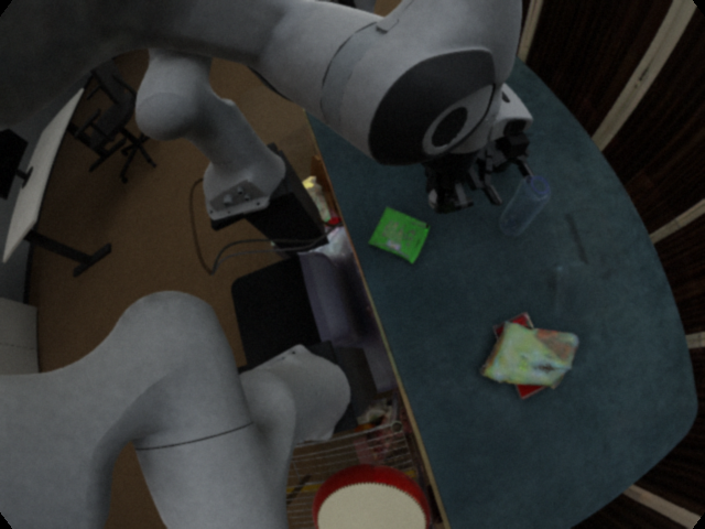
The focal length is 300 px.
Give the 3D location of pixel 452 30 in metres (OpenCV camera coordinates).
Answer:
(0.057, -0.133, 0.126)

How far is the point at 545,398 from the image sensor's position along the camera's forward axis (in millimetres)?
439

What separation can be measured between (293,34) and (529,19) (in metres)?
1.182

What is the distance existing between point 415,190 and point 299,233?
15.28 inches

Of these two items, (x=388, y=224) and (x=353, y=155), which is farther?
(x=353, y=155)

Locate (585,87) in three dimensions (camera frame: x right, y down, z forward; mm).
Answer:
(822, -624, 684)

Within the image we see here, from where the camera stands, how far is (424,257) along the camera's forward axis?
1.841ft

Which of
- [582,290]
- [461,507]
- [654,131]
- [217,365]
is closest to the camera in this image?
[217,365]

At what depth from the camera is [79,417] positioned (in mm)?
93

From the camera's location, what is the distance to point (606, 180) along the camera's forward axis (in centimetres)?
52.8

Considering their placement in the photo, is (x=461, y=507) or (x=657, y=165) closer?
(x=461, y=507)

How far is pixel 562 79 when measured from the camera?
76.9cm

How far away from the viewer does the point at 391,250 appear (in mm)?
573

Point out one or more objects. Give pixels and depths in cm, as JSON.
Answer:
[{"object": "green sachet packet", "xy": [403, 244], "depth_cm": 57.1}, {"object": "clear plastic water bottle", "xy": [511, 218], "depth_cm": 48.0}, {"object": "wrapped food bag", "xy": [521, 347], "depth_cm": 43.7}]

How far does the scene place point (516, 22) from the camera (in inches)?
5.20

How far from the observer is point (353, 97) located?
14.8cm

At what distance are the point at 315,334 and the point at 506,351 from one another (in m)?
0.795

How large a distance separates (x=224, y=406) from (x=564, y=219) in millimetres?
680
